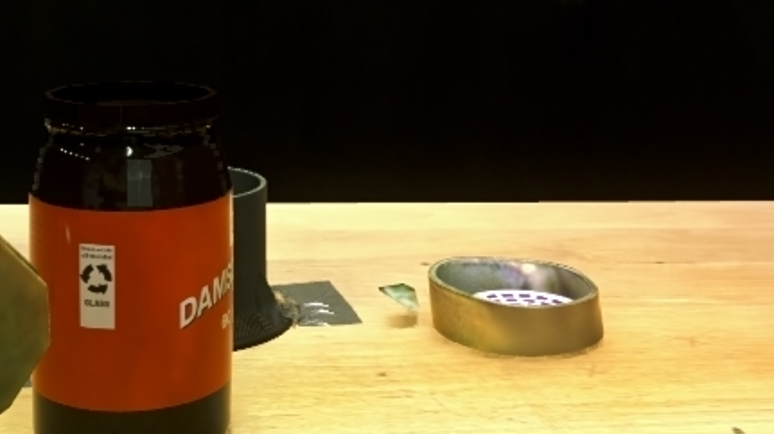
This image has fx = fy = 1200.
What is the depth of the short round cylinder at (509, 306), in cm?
54.7
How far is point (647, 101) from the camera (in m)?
1.105
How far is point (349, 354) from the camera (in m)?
0.535
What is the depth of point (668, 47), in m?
1.099
